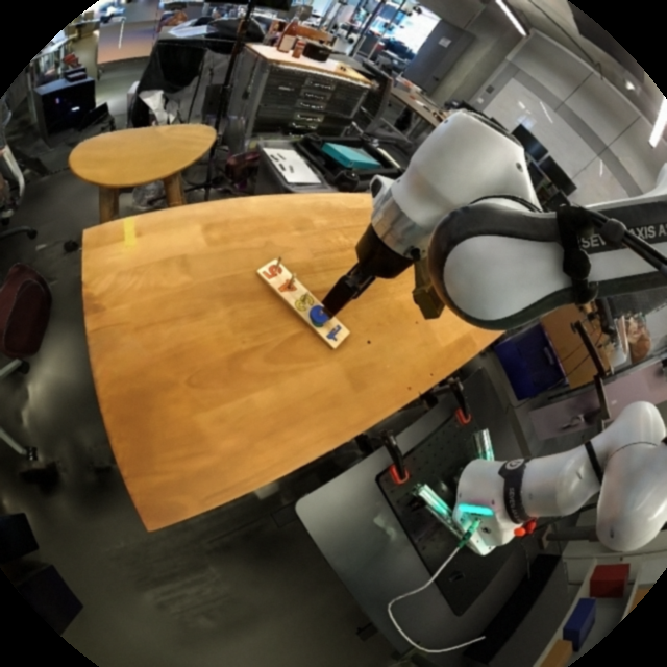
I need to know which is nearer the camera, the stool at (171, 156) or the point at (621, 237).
The point at (621, 237)

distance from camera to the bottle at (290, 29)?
~869 mm

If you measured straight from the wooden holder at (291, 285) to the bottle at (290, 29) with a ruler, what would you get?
~1609 mm

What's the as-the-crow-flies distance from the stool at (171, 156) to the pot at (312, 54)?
~1301 mm

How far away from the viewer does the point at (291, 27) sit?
~859 mm

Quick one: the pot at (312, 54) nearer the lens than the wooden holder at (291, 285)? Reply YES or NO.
NO

